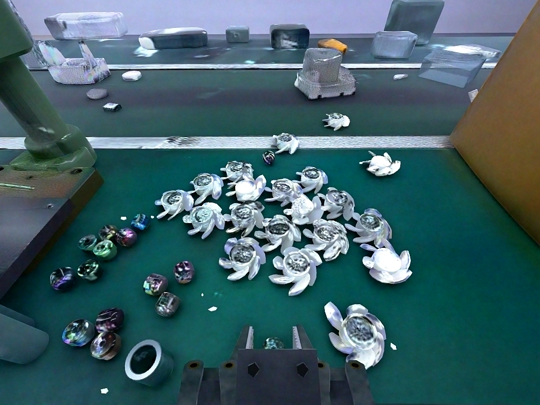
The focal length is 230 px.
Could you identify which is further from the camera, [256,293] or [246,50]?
[246,50]

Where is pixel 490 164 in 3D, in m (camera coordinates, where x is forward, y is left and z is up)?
(0.334, -0.314, 0.054)

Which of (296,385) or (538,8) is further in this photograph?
(538,8)

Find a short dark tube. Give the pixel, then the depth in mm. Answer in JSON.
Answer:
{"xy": [158, 376], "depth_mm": 172}

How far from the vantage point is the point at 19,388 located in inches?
7.19

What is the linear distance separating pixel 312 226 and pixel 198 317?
160 millimetres

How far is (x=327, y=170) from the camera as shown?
0.367 metres

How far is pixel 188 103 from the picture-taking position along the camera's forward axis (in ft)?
1.819

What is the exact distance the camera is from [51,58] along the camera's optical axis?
60.0 centimetres

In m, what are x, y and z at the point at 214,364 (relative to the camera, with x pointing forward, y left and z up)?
(0.193, 0.046, -0.133)

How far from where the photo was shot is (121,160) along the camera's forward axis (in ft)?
1.276

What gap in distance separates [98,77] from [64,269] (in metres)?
0.632

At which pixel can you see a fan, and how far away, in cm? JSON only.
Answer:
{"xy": [357, 336], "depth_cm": 19.4}

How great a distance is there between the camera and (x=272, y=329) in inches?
8.30

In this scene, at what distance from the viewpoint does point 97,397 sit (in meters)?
0.178

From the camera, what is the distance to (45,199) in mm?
271

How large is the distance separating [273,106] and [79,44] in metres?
0.510

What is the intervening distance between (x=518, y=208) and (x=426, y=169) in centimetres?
11.6

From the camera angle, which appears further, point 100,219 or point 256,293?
point 100,219
